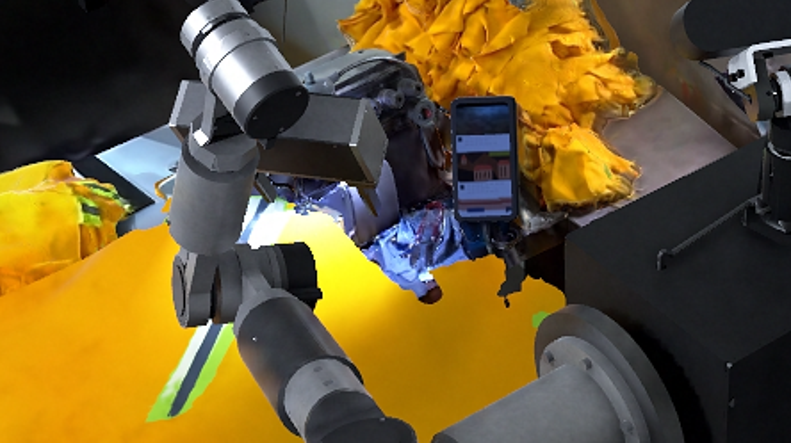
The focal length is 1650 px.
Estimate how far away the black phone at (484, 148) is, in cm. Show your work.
Actual span ≈ 15.7 cm
Opposite edges: (483, 96), (487, 222)
Span in the image = √((487 - 483)² + (222 - 96)²) = 126 px
Distance from the camera = focal length × actual span / span in the image = 1650 × 15.7 / 126 = 205.6 cm
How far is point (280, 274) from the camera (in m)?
1.371
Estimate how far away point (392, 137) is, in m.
2.071
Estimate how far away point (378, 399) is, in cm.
187.7
